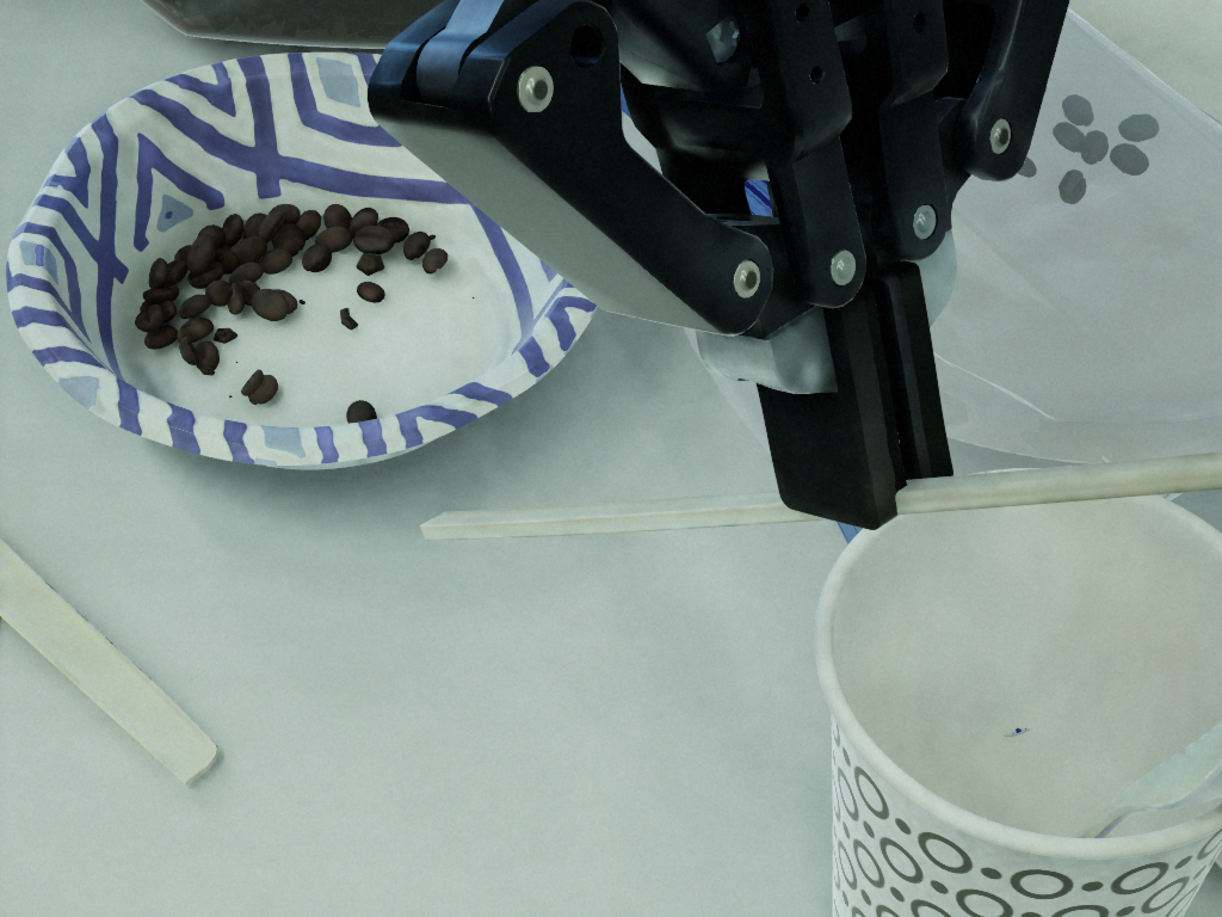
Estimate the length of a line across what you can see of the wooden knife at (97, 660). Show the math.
Real size ≈ 1.3 cm
Endpoints: (75, 684), (113, 644)
Size in pixels = √((113 − 75)² + (684 − 644)²) = 55 px
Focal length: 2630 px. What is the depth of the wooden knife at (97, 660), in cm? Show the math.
Distance from the camera = focal length × real size ÷ size in pixels = 2630 × 1.3 ÷ 55 = 62.2 cm
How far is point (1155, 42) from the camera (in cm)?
78.2
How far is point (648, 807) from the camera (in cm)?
58.9
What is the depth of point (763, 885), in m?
0.576
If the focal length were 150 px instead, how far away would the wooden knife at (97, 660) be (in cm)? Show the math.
Distance from the camera = focal length × real size ÷ size in pixels = 150 × 1.3 ÷ 55 = 3.5 cm
